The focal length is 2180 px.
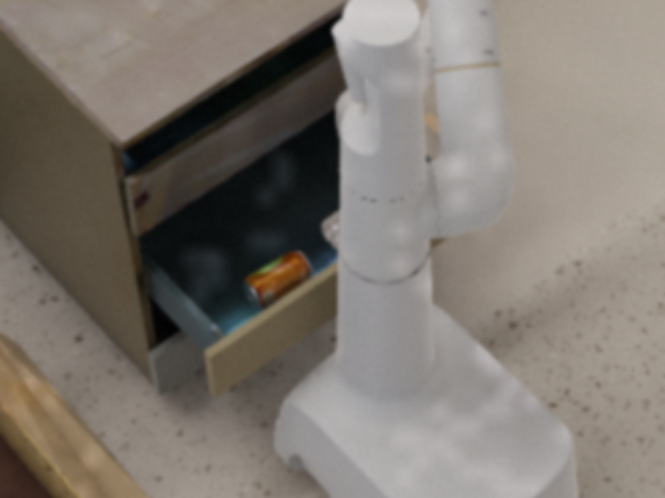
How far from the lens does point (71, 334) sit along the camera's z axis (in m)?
4.46

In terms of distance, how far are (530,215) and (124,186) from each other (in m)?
1.13

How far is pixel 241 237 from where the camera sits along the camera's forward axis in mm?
4166

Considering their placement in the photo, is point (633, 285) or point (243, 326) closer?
point (243, 326)

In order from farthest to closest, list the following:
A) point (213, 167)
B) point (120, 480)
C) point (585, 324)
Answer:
point (585, 324) > point (120, 480) > point (213, 167)

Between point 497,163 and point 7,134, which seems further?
point 7,134

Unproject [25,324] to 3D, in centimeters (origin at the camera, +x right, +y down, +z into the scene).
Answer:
(-63.0, 15.4, 447.6)

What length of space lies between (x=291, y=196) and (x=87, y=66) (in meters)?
0.62

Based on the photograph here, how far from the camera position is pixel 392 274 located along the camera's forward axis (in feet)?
12.06

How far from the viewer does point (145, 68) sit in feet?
12.25

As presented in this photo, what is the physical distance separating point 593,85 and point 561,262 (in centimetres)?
48.6

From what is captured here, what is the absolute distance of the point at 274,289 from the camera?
4.03 metres

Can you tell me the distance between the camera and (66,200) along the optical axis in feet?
13.38

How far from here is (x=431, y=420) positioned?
3974 millimetres

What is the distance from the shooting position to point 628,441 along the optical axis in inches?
168.13

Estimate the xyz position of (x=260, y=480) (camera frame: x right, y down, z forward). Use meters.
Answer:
(-0.140, 0.451, 4.244)

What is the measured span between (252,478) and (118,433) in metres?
0.29
